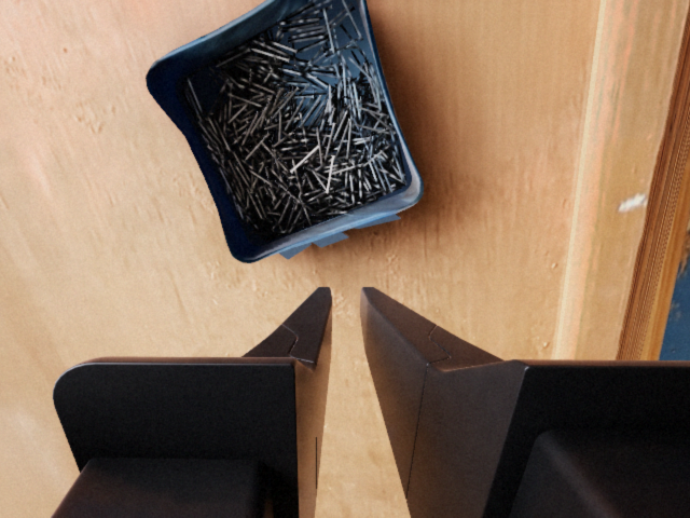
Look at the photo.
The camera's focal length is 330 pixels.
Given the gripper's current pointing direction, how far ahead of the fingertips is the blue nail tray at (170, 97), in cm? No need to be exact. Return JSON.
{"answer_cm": 9}
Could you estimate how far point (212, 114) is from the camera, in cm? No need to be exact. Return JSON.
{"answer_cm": 18}
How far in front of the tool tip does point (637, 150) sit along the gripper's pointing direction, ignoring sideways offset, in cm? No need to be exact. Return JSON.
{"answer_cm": 8}
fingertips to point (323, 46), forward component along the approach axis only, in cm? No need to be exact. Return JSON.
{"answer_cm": 9}
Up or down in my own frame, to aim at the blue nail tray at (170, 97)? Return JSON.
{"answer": "up"}
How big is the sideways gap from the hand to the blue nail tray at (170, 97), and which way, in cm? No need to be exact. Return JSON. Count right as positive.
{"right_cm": -9}
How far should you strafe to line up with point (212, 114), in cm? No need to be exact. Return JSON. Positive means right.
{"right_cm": -7}
